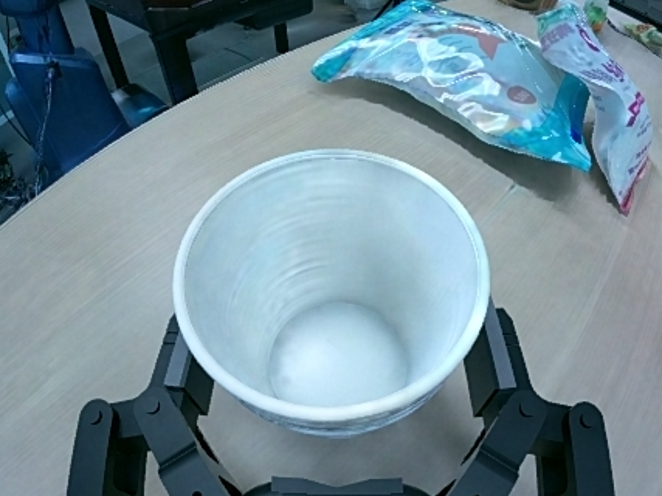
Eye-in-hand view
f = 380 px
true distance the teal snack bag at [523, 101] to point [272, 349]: 23.0 centimeters.
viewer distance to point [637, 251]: 19.7 centimeters.
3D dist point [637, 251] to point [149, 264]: 31.6 centimeters.
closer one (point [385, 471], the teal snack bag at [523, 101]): Point [385, 471].
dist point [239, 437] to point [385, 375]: 7.1 centimeters.
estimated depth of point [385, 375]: 14.2 centimeters.
